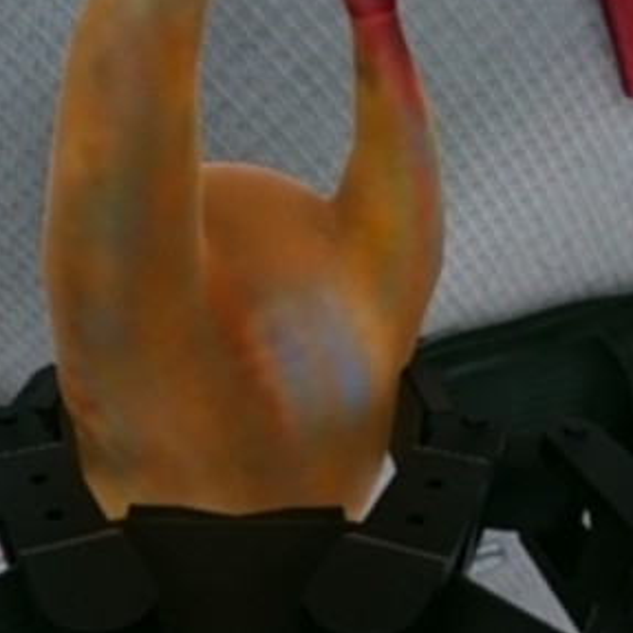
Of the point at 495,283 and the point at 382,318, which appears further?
the point at 495,283

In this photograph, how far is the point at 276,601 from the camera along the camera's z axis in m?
0.069

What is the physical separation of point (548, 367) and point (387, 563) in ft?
0.934

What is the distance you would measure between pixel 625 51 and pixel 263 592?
279 millimetres

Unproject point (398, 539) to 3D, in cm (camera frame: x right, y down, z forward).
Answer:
(1.0, 2.6, 7.2)

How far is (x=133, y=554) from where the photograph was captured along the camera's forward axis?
6.3 cm

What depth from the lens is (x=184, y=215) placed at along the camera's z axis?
0.269ft

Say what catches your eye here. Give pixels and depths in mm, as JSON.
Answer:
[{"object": "rubber chicken", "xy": [181, 320], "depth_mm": 92}]

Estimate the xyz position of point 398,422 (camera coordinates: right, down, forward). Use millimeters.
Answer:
(18, 23, 137)

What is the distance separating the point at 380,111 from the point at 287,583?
0.237 feet

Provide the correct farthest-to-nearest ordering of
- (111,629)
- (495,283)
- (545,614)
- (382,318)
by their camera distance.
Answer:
1. (545,614)
2. (495,283)
3. (382,318)
4. (111,629)

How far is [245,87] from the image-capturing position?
25.4cm

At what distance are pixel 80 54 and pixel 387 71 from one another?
4.9 cm

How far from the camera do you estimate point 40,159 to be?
26.1 cm

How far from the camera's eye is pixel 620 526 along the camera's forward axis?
0.271ft

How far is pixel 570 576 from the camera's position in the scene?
0.097 metres

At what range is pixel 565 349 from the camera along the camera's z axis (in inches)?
12.57

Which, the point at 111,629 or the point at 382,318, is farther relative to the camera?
the point at 382,318
